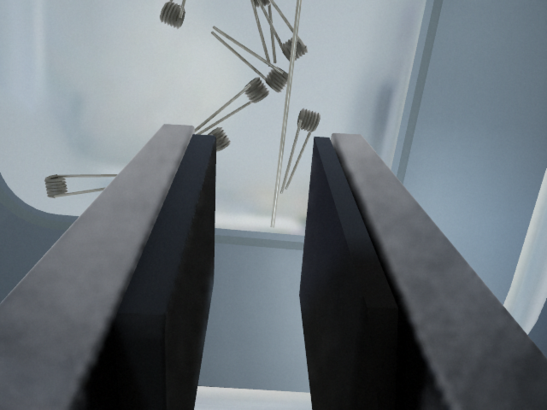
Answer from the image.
Query: depth of the straight wire near column 275, row 202
Result: The image puts the straight wire near column 275, row 202 at a depth of 110 mm.
Query: Taking 70 mm as the threshold, is the spot at column 95, row 380 beyond it from the camera?
Result: No.
Query: hey which is further back, the spot at column 527, row 373 or the metal coil near column 55, row 184
Result: Given the spot at column 527, row 373 and the metal coil near column 55, row 184, the farther one from the lens is the metal coil near column 55, row 184.
Query: At what distance from the camera does the spot at column 272, row 41 appear?
Result: The distance between the lens and the spot at column 272, row 41 is 102 mm.
Query: What distance is the spot at column 260, row 28 from the camera at?
Result: From the viewpoint of this photo, the spot at column 260, row 28 is 97 mm away.
Query: Is the spot at column 356, row 161 out past 30 mm from the camera?
Result: Yes.
Query: Depth to the spot at column 204, row 270, please.
Result: The distance between the camera and the spot at column 204, row 270 comes out to 60 mm.
Query: Estimate the camera's range to the spot at column 211, row 213.
Result: The spot at column 211, row 213 is at a depth of 67 mm.
